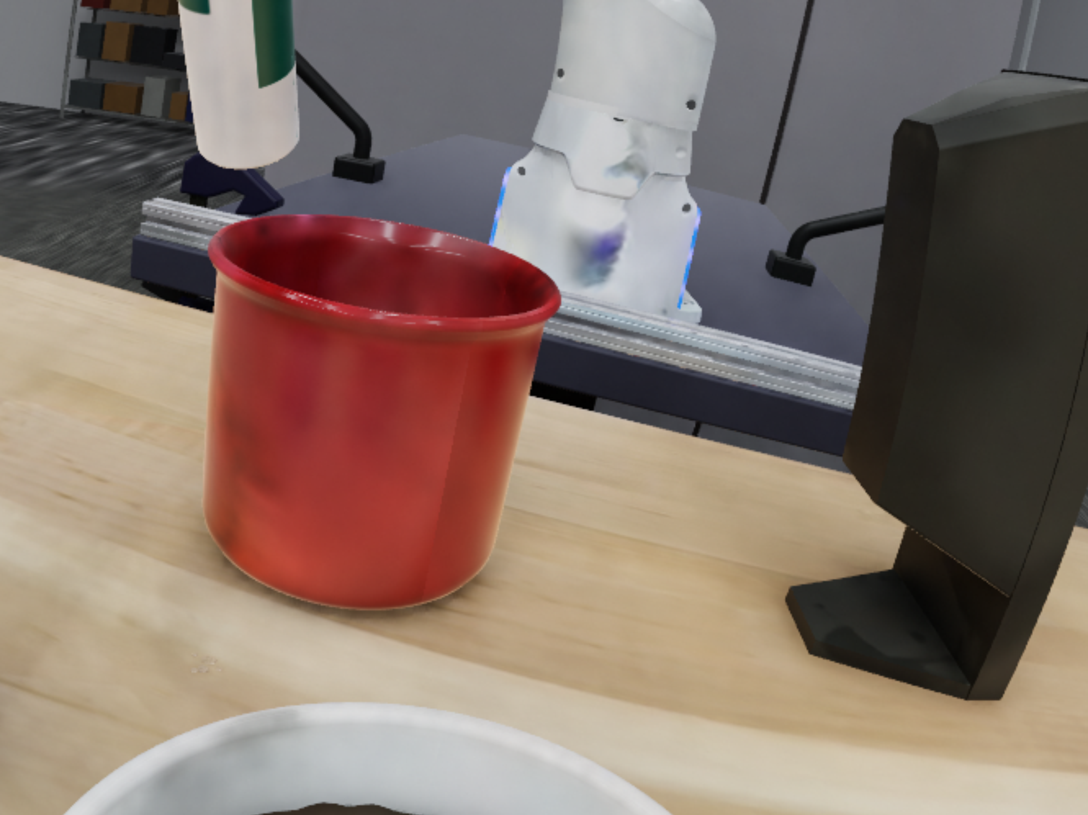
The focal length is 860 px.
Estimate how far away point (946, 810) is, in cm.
16.1
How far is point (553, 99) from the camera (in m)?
0.587
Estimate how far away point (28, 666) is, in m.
0.159
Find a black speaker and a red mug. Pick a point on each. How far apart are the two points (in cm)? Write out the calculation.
Black speaker: pixel (990, 339), depth ≈ 17.9 cm
Red mug: pixel (370, 373), depth ≈ 17.9 cm
Difference across the image ≈ 14.2 cm
Depth difference = 17.9 − 17.9 = 0.0 cm
Distance = √(difference across the image² + depth difference²) = √(14.2² + 0.0²) = 14.2 cm
